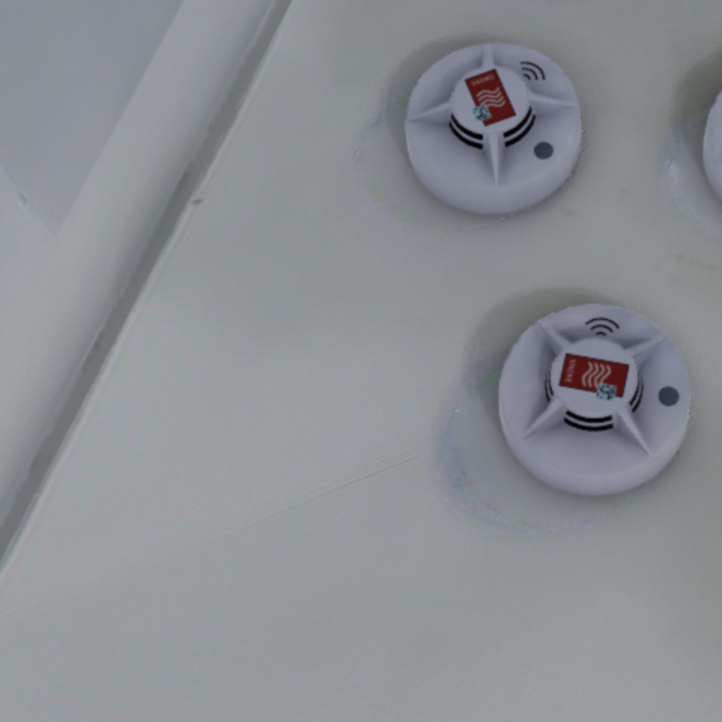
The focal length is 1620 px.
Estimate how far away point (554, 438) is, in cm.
80.5
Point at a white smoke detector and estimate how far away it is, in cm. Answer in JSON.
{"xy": [506, 154], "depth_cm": 87.2}
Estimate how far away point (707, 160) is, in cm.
87.3
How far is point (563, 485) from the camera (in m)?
0.81
